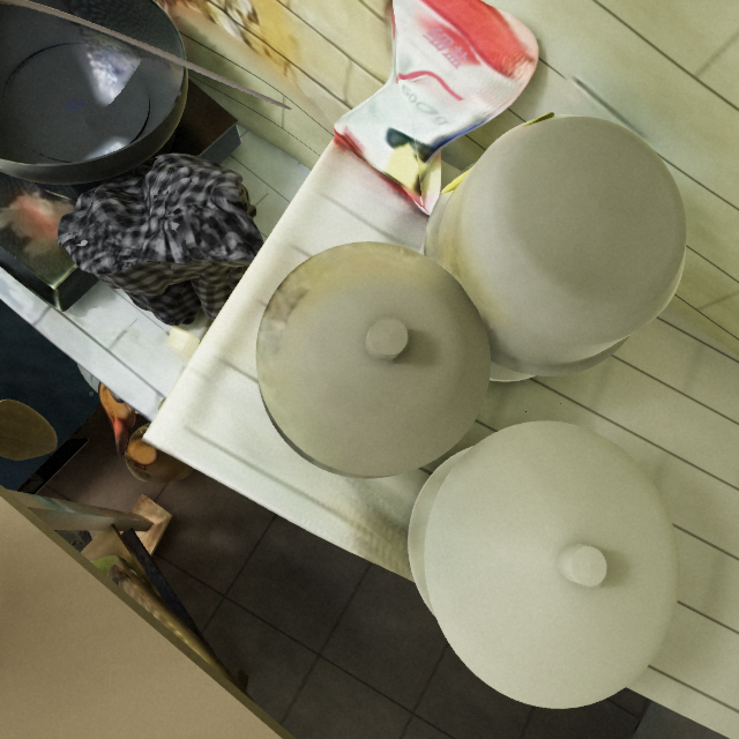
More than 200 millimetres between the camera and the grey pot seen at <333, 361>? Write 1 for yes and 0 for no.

1

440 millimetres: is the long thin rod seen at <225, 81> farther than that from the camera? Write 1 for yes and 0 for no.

1

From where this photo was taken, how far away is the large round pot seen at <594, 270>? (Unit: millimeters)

403

